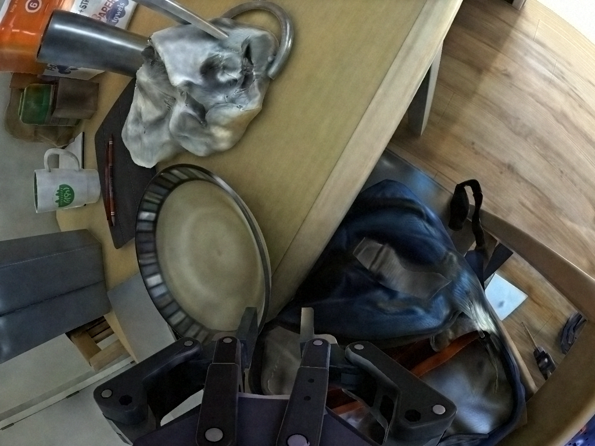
Q1. From where the camera is, is the steel tumbler at [100, 39] the more distant one compared to the white mug at [80, 180]?
A. No
B. Yes
A1. A

Q2. If you measured from the camera, how much farther would the small carton at [72, 92] be than the white crumpled cloth at [194, 115]?
A. 5.0 inches
B. 13.0 inches
C. 8.1 inches
D. 21.0 inches
A2. A

Q3. Depth estimate for point [498, 130], please.
A. 27.3 inches
B. 57.4 inches
C. 120.6 inches
A3. A

Q4. Distance from camera to point [100, 197]: does it exceed 10 inches?
A. No
B. Yes
A4. B

Q5. What distance separates the steel tumbler at [100, 39] from the small carton at [72, 92]?
A. 19.1 inches
B. 36.6 inches
C. 5.2 inches
D. 10.0 inches
A5. D

Q6. Distance from camera to point [494, 385]: does it exceed 12 inches?
A. Yes
B. No
A6. B

Q7. Which would the camera see as farther away: point [526, 75] or point [386, 289]?
A. point [526, 75]
B. point [386, 289]
A7. A

